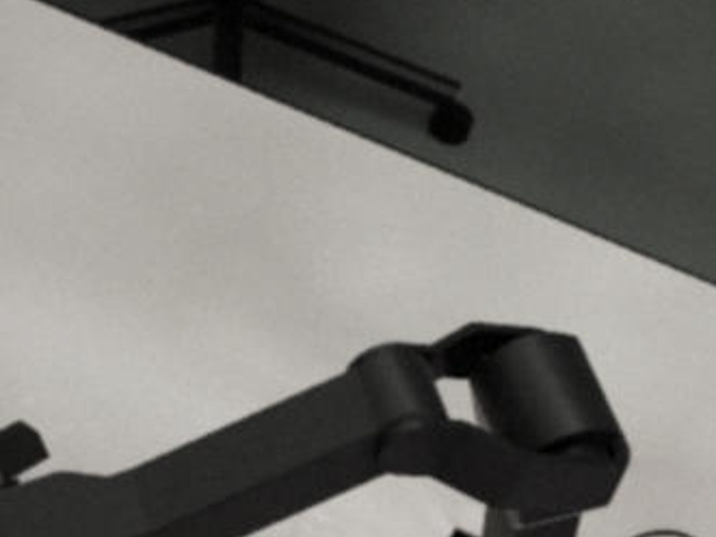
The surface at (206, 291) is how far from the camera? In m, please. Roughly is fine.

The surface at (206, 291) sits about 1.5 metres away.

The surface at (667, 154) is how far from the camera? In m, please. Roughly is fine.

The surface at (667, 154) sits about 2.8 metres away.

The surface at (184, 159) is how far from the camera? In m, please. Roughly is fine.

The surface at (184, 159) sits about 1.6 metres away.

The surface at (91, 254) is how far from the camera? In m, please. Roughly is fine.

The surface at (91, 254) sits about 1.5 metres away.

